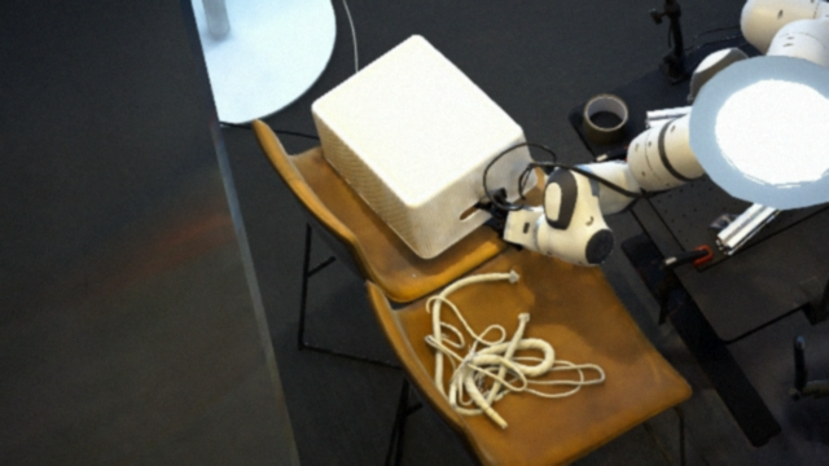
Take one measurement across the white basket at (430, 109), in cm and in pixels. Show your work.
Real size ≈ 31.7 cm
Opposite edges: (363, 199), (476, 86)
Apparent size = √((476 − 363)² + (199 − 86)²) = 160 px
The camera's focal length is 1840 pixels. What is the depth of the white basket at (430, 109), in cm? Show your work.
Depth = focal length × real size / apparent size = 1840 × 31.7 / 160 = 364.6 cm
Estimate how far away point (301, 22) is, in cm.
482.2
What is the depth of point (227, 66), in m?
4.759
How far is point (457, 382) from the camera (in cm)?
346.3
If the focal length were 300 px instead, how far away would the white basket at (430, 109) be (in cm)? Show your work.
Depth = focal length × real size / apparent size = 300 × 31.7 / 160 = 59.4 cm
